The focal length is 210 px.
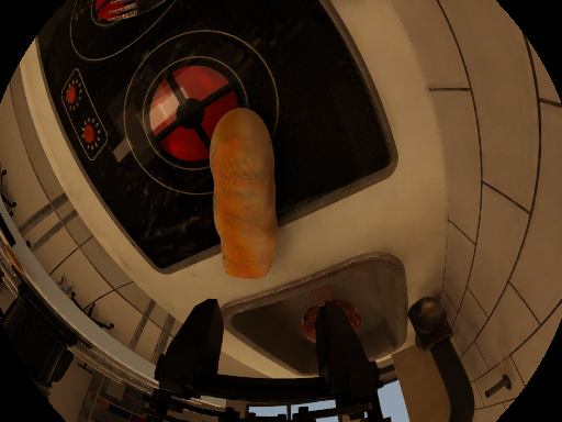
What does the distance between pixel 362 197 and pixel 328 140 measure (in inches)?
1.66

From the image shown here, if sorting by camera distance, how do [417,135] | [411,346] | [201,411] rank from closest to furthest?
[201,411] → [417,135] → [411,346]

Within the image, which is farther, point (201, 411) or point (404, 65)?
point (404, 65)

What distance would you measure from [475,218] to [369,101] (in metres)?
0.098

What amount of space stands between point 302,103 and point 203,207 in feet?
0.258

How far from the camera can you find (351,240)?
133 mm

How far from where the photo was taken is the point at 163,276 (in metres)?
0.152

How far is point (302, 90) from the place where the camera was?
8.7 centimetres

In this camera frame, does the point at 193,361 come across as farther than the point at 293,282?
No

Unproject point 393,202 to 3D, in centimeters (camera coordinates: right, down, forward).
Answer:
(7.2, -0.5, 12.0)

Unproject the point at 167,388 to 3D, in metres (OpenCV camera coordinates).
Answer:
(-0.045, 0.070, 0.052)

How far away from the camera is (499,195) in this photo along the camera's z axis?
2.45 inches

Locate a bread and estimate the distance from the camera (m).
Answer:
(250,158), 0.080 m

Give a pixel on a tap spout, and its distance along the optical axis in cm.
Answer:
[450,358], 10.7 cm

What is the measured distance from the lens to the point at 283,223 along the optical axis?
0.398 ft

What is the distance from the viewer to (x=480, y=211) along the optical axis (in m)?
0.083

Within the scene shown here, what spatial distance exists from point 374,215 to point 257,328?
18.2 centimetres

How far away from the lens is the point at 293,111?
92 mm

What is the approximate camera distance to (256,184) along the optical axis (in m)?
0.086
